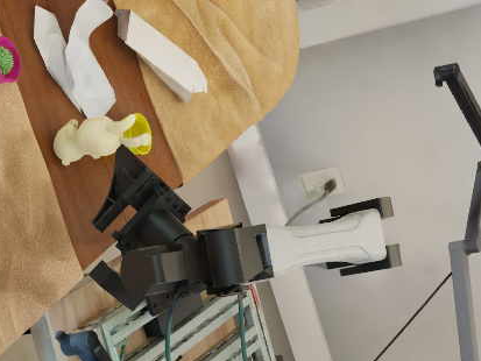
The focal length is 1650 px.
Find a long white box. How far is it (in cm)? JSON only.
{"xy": [129, 29], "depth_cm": 235.6}
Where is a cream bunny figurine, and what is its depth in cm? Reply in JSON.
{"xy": [98, 135], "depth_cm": 215.8}
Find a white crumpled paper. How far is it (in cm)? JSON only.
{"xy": [72, 72], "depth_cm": 225.8}
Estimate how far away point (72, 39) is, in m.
2.252
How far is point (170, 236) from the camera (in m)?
2.036
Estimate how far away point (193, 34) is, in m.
2.556
